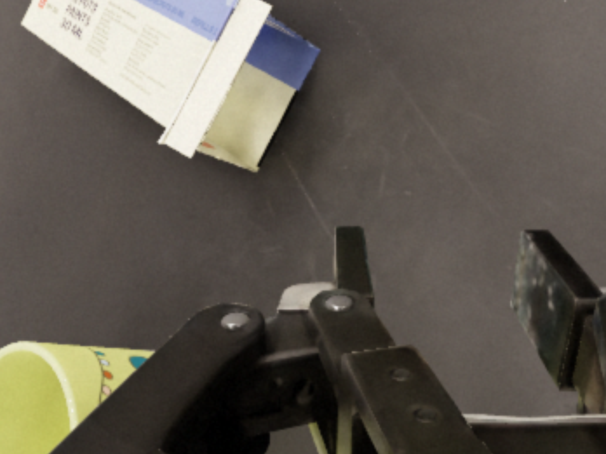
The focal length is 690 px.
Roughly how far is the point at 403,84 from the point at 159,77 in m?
0.125

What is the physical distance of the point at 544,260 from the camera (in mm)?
149

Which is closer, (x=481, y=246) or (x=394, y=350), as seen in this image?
(x=394, y=350)

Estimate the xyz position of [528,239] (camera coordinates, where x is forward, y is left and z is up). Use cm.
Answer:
(16.0, -5.3, -0.3)

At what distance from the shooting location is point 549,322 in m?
0.145

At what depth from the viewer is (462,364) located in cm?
27.1

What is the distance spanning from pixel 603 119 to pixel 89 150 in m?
0.318

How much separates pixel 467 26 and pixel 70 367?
0.218 metres

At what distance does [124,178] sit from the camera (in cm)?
42.3

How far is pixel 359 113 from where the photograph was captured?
32.5 cm

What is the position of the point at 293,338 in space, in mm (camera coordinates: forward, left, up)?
(124, 2, -20)

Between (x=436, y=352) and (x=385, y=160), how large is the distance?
0.291 ft

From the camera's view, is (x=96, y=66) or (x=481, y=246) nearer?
(x=481, y=246)

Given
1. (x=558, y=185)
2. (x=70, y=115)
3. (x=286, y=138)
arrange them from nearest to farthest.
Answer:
(x=558, y=185), (x=286, y=138), (x=70, y=115)

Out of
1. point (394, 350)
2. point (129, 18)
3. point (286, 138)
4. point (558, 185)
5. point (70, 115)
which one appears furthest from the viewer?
point (70, 115)

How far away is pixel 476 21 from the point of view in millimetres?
297

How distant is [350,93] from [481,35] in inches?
2.68

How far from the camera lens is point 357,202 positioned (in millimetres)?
316

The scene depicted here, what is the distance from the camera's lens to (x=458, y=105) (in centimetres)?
29.4

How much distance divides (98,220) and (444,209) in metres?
0.234

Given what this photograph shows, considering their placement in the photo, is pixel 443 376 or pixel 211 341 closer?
pixel 211 341

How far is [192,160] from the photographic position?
389 millimetres

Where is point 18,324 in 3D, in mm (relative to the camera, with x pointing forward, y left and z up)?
(459, 186, -64)
